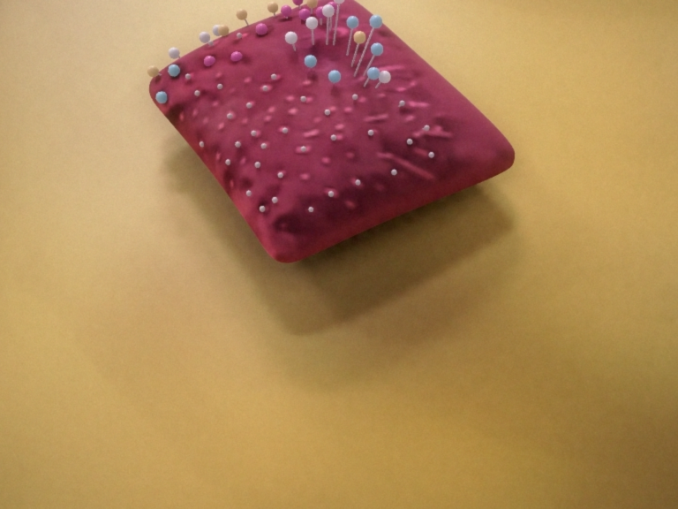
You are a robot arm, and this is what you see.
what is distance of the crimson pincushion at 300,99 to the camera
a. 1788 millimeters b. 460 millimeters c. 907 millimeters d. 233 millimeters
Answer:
d. 233 millimeters
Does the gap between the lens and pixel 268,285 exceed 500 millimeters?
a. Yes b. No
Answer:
b. No
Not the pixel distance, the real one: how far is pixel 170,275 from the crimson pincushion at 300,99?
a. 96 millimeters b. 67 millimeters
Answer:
b. 67 millimeters
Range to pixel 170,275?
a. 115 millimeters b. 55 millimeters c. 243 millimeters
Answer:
c. 243 millimeters
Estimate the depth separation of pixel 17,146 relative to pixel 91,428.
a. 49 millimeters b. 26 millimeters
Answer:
a. 49 millimeters
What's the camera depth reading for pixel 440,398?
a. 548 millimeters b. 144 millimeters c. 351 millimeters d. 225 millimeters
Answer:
d. 225 millimeters
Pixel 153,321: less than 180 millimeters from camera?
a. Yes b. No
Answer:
b. No
